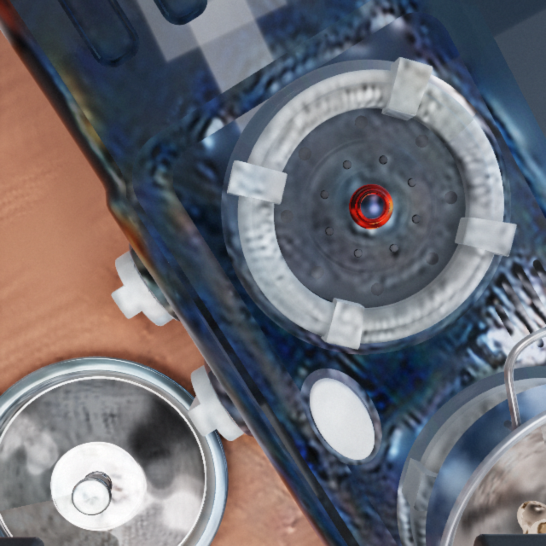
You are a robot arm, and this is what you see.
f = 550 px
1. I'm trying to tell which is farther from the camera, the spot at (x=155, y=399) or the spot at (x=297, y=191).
the spot at (x=155, y=399)
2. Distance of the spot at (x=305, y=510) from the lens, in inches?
around 7.1 inches
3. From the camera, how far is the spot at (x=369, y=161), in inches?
around 6.6 inches
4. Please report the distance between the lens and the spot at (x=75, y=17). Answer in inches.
around 6.3 inches
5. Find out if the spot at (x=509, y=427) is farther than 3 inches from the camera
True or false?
true
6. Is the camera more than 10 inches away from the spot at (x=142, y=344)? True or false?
false
